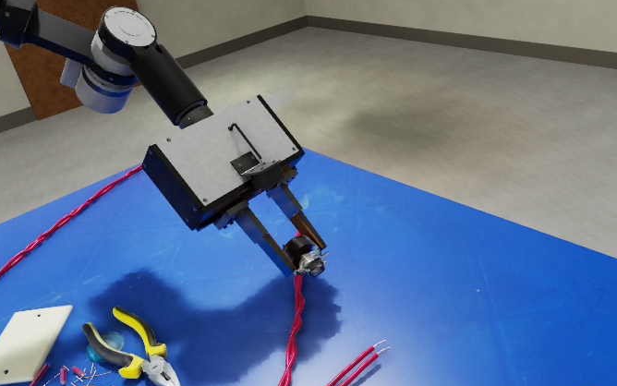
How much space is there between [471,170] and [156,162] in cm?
197.0

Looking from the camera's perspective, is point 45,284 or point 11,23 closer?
point 11,23

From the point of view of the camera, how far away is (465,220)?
2.303 ft

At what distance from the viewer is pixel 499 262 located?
61.9 cm

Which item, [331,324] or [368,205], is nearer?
[331,324]

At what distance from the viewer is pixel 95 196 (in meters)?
0.902

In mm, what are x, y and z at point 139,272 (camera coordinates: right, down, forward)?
(-207, 99, 714)

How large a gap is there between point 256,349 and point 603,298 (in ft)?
1.148

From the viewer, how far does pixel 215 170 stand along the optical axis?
22.20 inches

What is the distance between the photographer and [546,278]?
584 mm

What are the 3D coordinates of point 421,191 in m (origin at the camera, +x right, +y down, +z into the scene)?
(0.157, -0.002, 0.780)

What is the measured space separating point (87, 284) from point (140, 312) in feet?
0.348

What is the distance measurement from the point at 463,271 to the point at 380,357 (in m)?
0.153

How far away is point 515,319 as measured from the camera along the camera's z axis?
54.0 cm

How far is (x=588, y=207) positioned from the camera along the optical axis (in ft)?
6.486

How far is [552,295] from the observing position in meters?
0.560

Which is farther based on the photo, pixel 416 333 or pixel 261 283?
pixel 261 283
